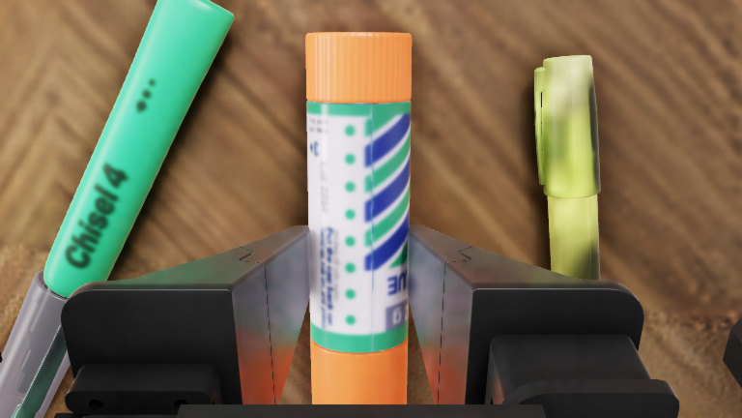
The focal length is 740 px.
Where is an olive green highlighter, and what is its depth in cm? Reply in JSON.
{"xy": [578, 226], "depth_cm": 19.4}
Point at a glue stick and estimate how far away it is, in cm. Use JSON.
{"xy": [363, 272], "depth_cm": 18.0}
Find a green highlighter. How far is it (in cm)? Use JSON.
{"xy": [151, 104], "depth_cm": 18.4}
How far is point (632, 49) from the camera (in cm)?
19.8
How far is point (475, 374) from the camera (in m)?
0.128
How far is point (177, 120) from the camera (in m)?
0.189
